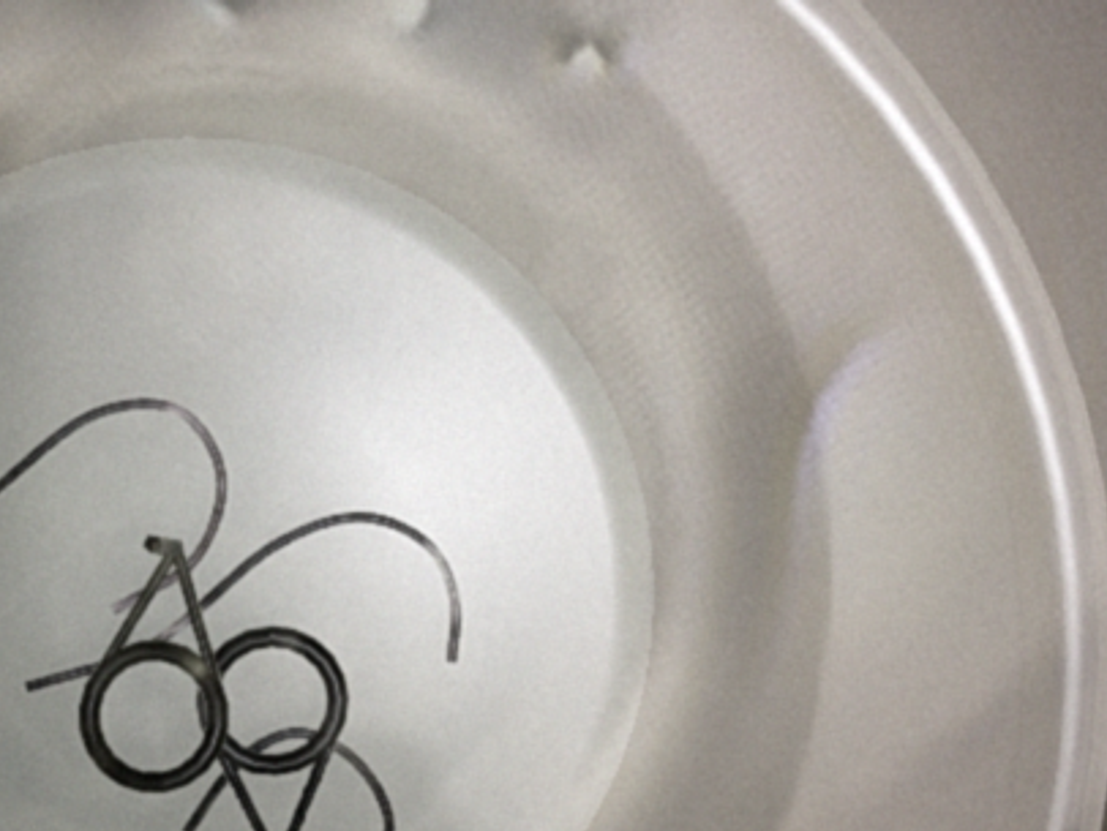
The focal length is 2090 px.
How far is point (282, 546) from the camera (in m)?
0.171
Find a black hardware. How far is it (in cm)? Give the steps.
Pixel: (132, 652)
Edge pixels: (109, 645), (225, 694)
Size in pixels = sqrt((225 - 109)^2 + (694 - 645)^2) = 126 px
Physical size ≈ 1.0 cm
Distance = focal length * physical size / size in pixels = 2090 * 1.0 / 126 = 16.6 cm
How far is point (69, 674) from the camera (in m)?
0.171
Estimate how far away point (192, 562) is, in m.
0.170
